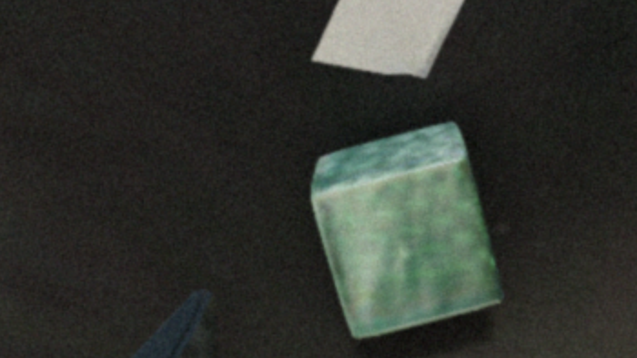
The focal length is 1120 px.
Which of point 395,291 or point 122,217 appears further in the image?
point 122,217

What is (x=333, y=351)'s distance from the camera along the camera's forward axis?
23.9cm

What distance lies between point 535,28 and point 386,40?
0.030 metres

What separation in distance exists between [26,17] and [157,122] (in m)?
0.032

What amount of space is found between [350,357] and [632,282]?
0.204ft

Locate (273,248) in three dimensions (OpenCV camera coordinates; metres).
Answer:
(-0.009, 0.014, 0.233)

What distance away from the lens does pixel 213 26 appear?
22.2 centimetres

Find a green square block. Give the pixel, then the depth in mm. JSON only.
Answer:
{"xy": [390, 229], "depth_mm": 200}

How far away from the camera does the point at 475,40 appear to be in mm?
220

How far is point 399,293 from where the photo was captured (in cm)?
20.3

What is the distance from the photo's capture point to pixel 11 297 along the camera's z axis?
239mm

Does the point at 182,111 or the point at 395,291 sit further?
the point at 182,111

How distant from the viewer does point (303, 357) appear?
0.239 m

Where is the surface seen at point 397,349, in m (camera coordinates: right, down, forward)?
(0.017, 0.037, 0.238)

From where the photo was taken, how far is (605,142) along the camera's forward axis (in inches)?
8.83

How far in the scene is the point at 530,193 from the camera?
228 mm

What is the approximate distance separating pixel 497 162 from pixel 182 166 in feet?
0.210
